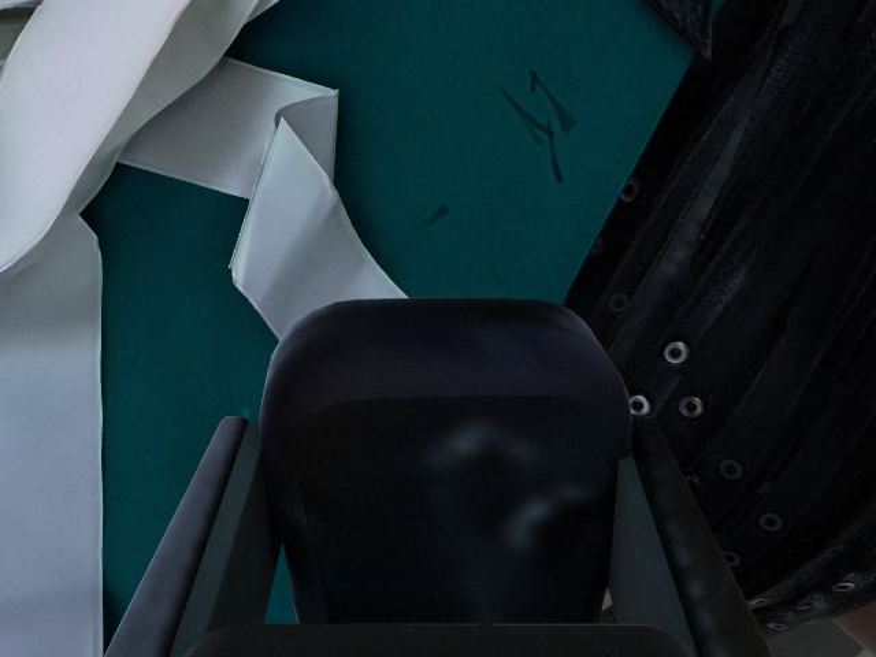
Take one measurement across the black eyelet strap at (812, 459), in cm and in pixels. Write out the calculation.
Actual size ≈ 1.9 cm
Endpoints: (798, 449), (833, 474)
Size in pixels = √((833 - 798)² + (474 - 449)²) = 43 px
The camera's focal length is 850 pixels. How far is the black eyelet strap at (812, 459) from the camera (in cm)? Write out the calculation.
Depth = focal length · actual size / size in pixels = 850 · 1.9 / 43 = 37.6 cm
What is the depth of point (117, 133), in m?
0.287
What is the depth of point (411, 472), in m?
0.112
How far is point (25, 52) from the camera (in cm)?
24.3
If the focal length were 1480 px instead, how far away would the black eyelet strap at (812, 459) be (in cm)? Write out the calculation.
Depth = focal length · actual size / size in pixels = 1480 · 1.9 / 43 = 65.4 cm
